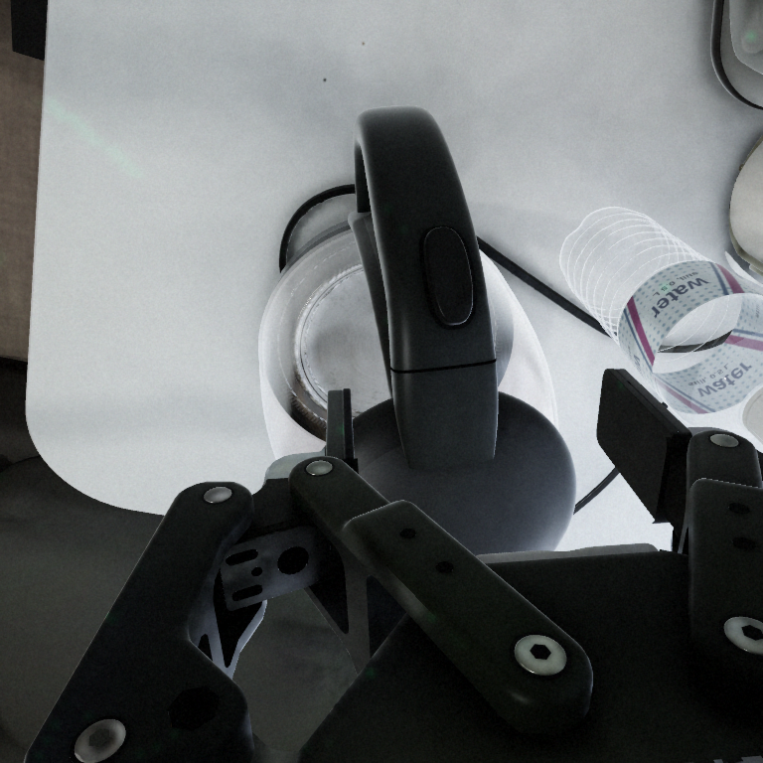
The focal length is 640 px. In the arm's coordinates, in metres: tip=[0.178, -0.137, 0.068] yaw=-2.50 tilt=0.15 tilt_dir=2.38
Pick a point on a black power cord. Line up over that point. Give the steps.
Black power cord: pixel (487, 248)
Where the gripper would land: (441, 327)
Offset right in the picture ≈ 0.062 m
Offset up in the picture ≈ -0.042 m, ignoring height (the point only appears above the landing spot because of the viewpoint)
Picture right, in the arm's axes = (cos(yaw), sin(yaw)) = (cos(-2.50), sin(-2.50)) = (-0.801, -0.598)
Picture up, in the arm's axes = (-sin(yaw), cos(yaw)) = (0.598, -0.801)
Move = offset right * picture right + offset up * picture up = 0.062 * (-0.801, -0.598) + (-0.042) * (0.598, -0.801) = (-0.075, -0.003) m
New position = tip + move = (0.178, -0.137) + (-0.075, -0.003) = (0.103, -0.140) m
Distance to move = sqrt((-0.075)^2 + (-0.003)^2) = 0.075 m
Lined up already (within 0.02 m)? 0.075 >= 0.02, so no
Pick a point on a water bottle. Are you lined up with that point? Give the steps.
Water bottle: pixel (715, 347)
Where the gripper would land: (441, 327)
Offset right in the picture ≈ 0.119 m
Offset up in the picture ≈ -0.031 m
Picture right, in the arm's axes = (cos(yaw), sin(yaw)) = (cos(-2.50), sin(-2.50)) = (-0.801, -0.598)
Picture up, in the arm's axes = (-sin(yaw), cos(yaw)) = (0.598, -0.801)
Move = offset right * picture right + offset up * picture up = 0.119 * (-0.801, -0.598) + (-0.031) * (0.598, -0.801) = (-0.114, -0.046) m
New position = tip + move = (0.178, -0.137) + (-0.114, -0.046) = (0.064, -0.183) m
Distance to move = sqrt((-0.114)^2 + (-0.046)^2) = 0.123 m
Lined up (within 0.02 m)? 0.123 >= 0.02, so no
